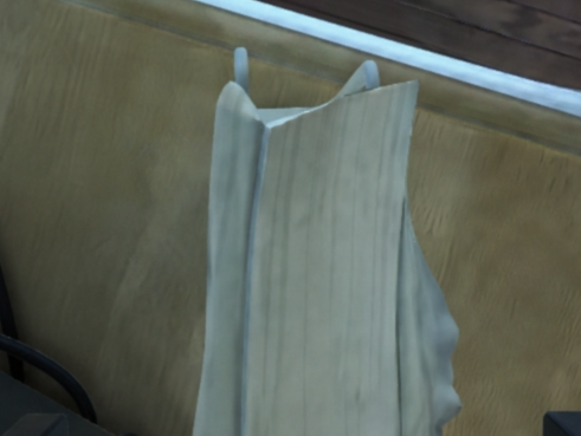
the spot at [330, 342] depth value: 5.6 inches
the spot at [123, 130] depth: 12.1 inches
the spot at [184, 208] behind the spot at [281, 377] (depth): 6.7 inches
